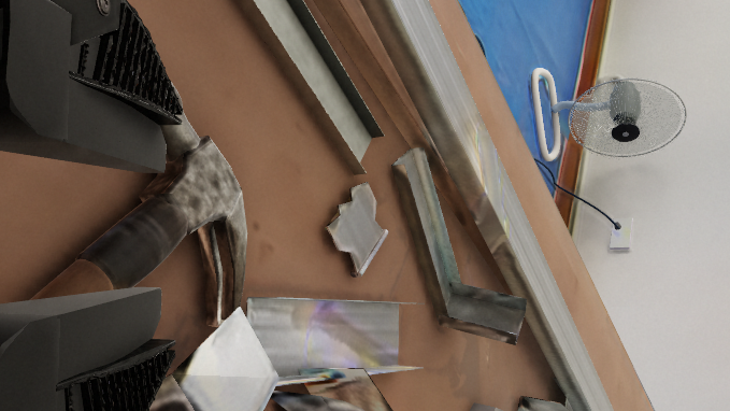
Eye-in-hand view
Input: How far back from the lens is pixel <467, 186>? Measure in metres.
Output: 0.500 m
Input: dist the small metal scrap seen at <359, 229> to the bent metal channel offcut seen at <499, 319>? Measure in metres.
Output: 0.153 m
Input: depth of the long silver metal channel seen at <440, 90>
Measure in metres.
Output: 0.447 m
Input: Depth reading at the small metal scrap seen at <359, 229>? Measure in metres.
Output: 0.412 m
